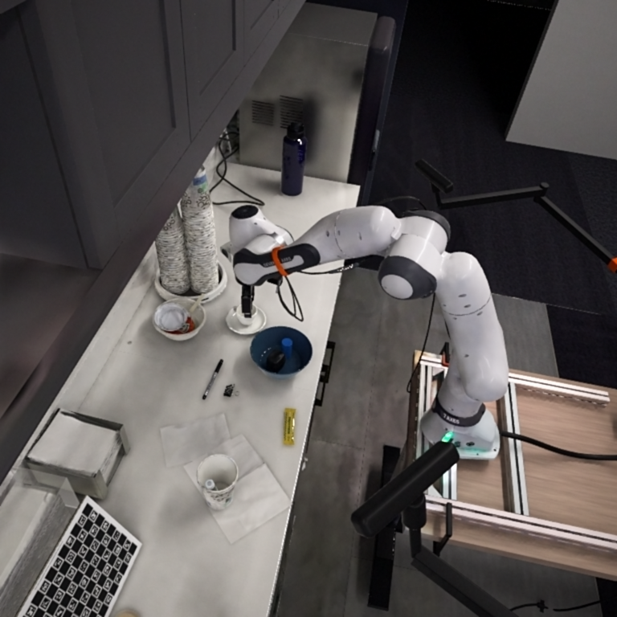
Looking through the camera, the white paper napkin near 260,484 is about 128 cm away.
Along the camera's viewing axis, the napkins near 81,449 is 122 cm out.
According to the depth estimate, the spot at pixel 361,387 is 257 cm from the camera.
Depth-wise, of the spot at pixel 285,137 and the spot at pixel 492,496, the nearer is the spot at pixel 492,496.
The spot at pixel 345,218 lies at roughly 114 cm from the camera.
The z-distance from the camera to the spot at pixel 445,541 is 132 cm.
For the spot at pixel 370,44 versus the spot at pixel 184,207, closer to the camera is the spot at pixel 184,207.
